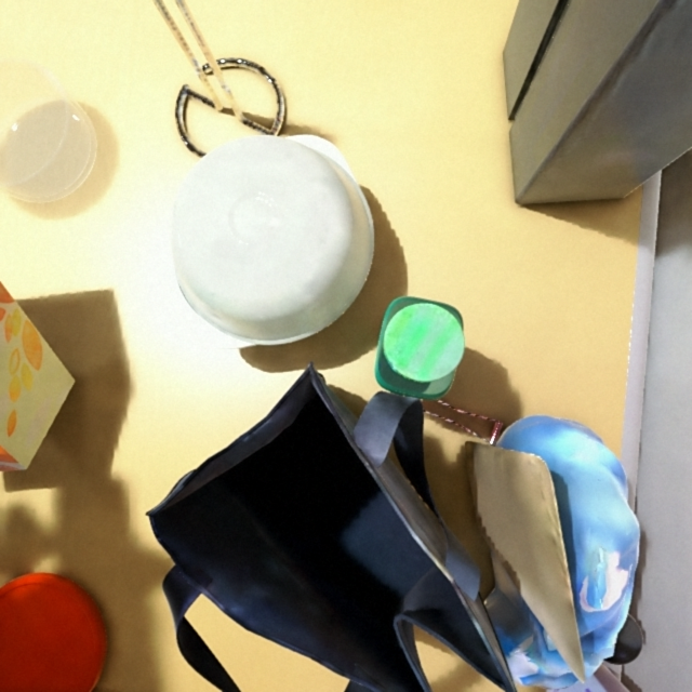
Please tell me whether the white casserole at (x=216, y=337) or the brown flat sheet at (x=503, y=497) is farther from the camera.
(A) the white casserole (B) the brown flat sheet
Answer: (A) the white casserole
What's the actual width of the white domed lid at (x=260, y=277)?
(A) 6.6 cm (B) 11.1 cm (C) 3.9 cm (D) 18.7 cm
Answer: (D) 18.7 cm
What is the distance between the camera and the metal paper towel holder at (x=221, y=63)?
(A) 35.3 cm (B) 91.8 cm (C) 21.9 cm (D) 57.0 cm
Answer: (D) 57.0 cm
